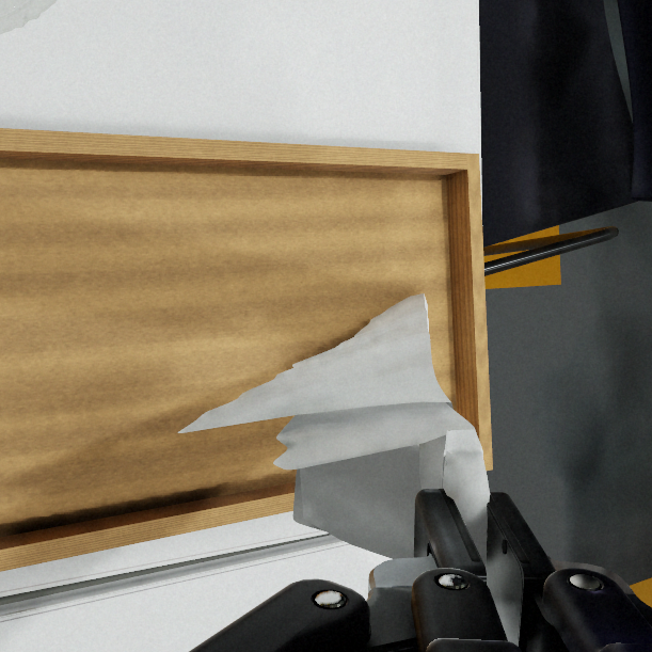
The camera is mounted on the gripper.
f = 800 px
Prompt: please estimate depth for the white paper napkin located at column 366, row 422
Response: 0.20 metres

Prompt: please estimate depth for the wooden tray located at column 43, row 550
Response: 0.29 metres

Prompt: please estimate depth for pixel column 21, row 279
Response: 0.31 metres

Prompt: please estimate depth for pixel column 524, row 642
Response: 0.13 metres

Prompt: please estimate depth for pixel column 111, row 169
Response: 0.32 metres

Prompt: please estimate depth for pixel column 88, row 74
Response: 0.33 metres

